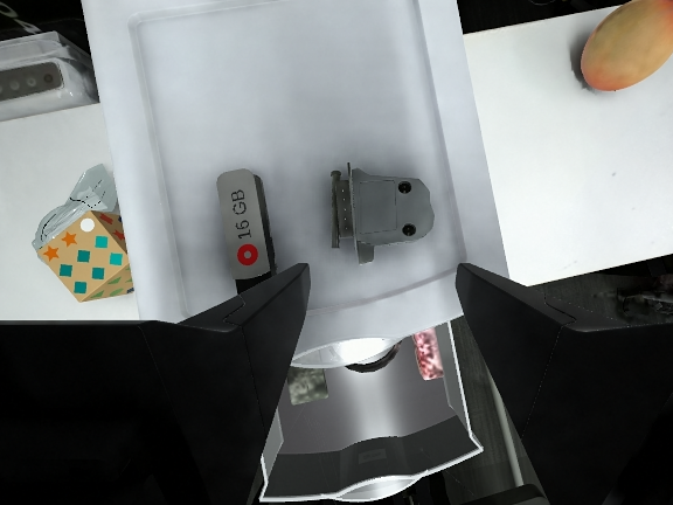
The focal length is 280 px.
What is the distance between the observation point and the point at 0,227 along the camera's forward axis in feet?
1.097

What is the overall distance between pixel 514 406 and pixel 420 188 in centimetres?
8.5

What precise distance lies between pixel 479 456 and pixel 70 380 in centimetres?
149.0

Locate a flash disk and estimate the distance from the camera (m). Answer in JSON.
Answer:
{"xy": [252, 225], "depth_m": 0.129}

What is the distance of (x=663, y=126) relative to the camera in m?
0.286

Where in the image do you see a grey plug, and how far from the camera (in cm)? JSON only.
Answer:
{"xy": [387, 214], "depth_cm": 12.0}

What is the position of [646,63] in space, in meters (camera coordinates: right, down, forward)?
(0.298, -0.180, 0.237)

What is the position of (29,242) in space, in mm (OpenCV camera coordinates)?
(-318, -10, 332)

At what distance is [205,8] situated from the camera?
0.143 metres

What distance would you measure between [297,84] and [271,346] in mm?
125

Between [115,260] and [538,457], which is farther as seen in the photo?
[115,260]

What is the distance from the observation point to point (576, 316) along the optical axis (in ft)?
0.190

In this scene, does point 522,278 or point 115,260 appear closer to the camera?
point 115,260

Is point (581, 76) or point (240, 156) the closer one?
point (240, 156)

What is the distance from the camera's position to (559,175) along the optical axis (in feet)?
0.964

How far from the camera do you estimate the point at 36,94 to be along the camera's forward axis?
28.04 inches

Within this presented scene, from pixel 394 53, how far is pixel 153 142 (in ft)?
0.410

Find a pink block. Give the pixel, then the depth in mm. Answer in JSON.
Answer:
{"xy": [431, 358], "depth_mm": 217}

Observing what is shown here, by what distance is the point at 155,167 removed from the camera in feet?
0.467

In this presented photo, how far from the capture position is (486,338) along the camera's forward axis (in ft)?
0.273
